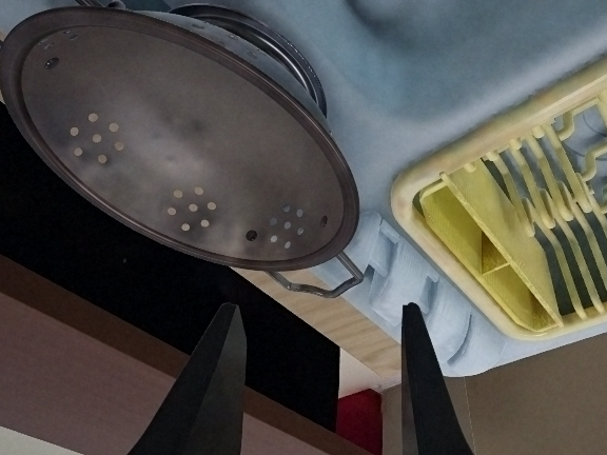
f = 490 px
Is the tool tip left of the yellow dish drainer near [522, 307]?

yep

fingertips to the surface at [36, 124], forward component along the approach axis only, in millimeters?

~63 millimeters

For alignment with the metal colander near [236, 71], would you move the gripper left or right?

left

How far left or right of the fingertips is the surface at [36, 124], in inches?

3.4 inches left

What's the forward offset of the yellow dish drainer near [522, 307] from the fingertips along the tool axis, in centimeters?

~10.7 centimeters

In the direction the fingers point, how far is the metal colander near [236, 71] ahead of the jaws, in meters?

~0.036 meters

